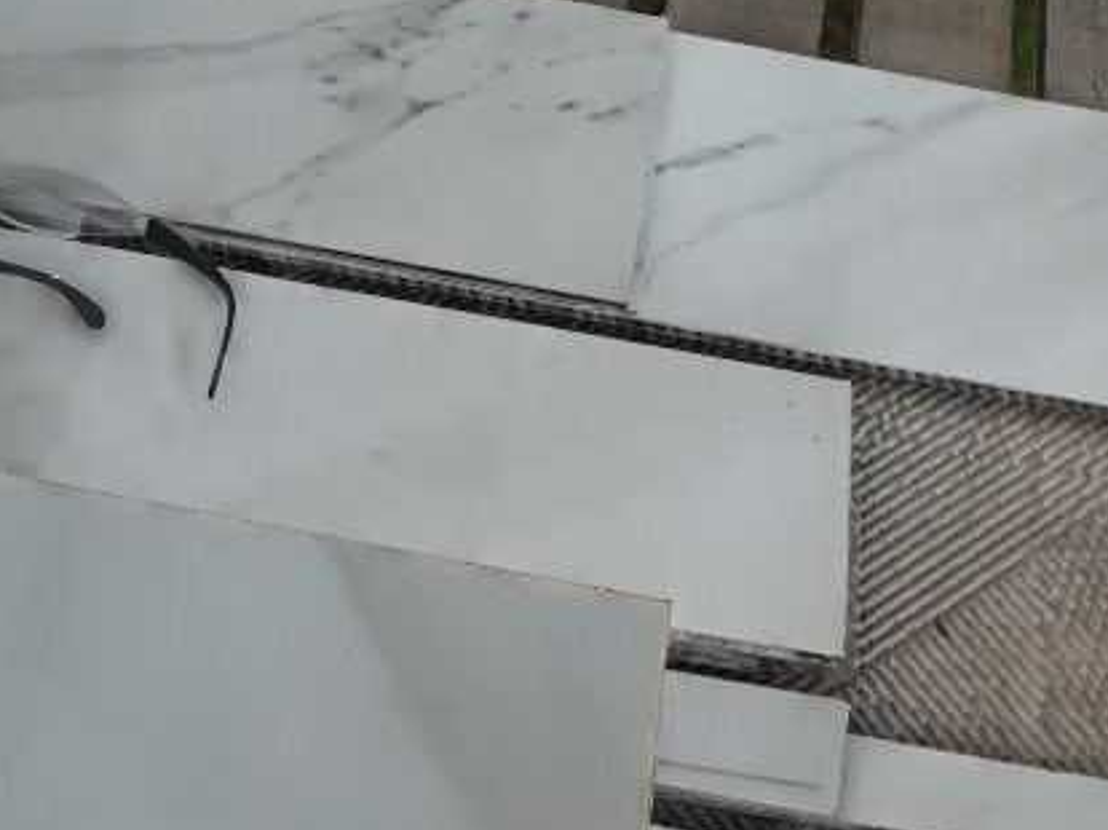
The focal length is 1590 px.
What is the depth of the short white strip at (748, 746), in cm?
65.1
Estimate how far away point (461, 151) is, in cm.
79.7
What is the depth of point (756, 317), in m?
0.767
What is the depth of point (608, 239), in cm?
77.4
